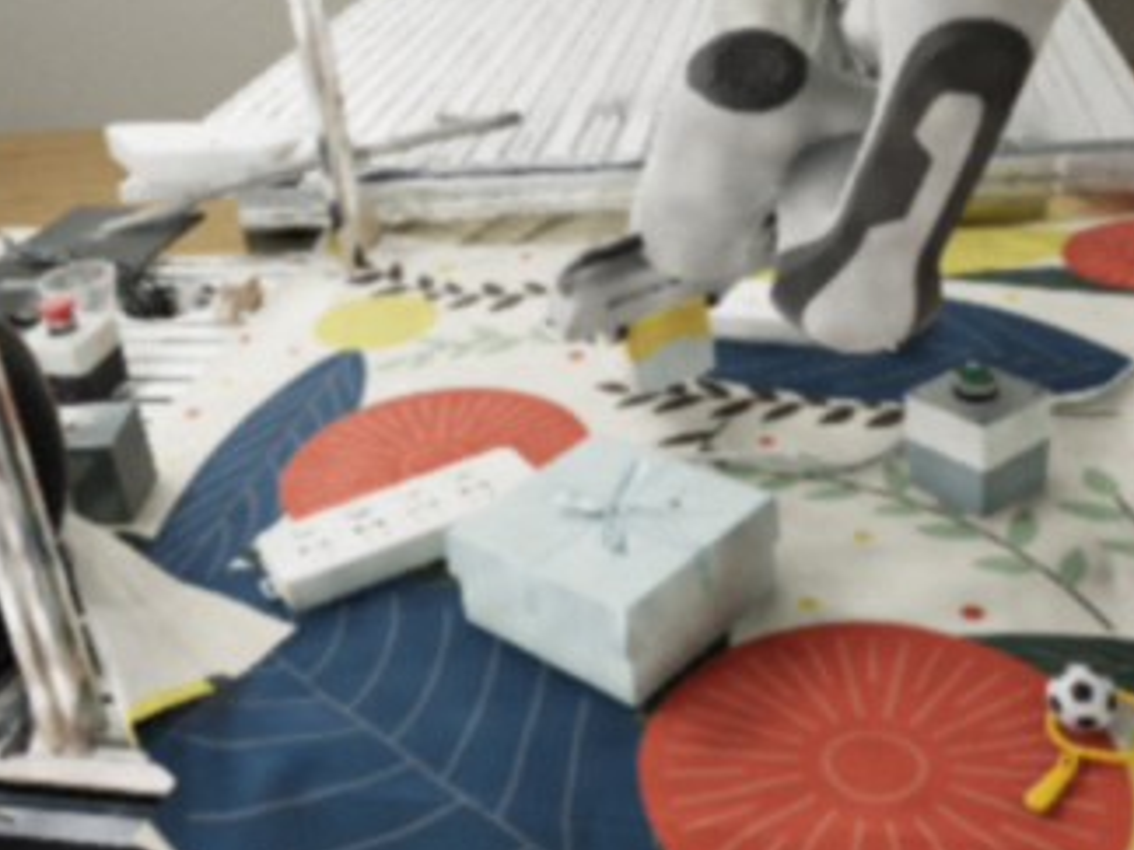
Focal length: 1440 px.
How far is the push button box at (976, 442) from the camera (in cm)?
97.2
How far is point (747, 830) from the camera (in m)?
0.754
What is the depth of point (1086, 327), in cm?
118.3
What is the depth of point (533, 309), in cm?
137.8
